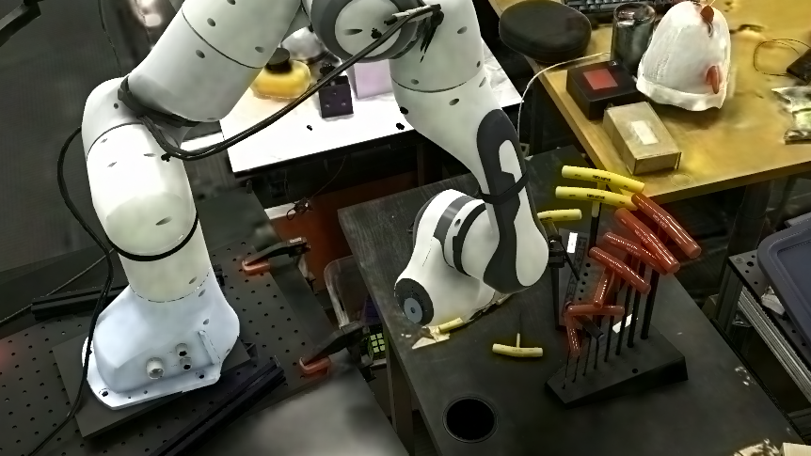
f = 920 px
Operator: Not the length, the width: how wide is the white plush toy at x=700, y=48? Answer in a sentence.
Robot: From the image, the width of the white plush toy at x=700, y=48 is estimated at 0.17 metres.
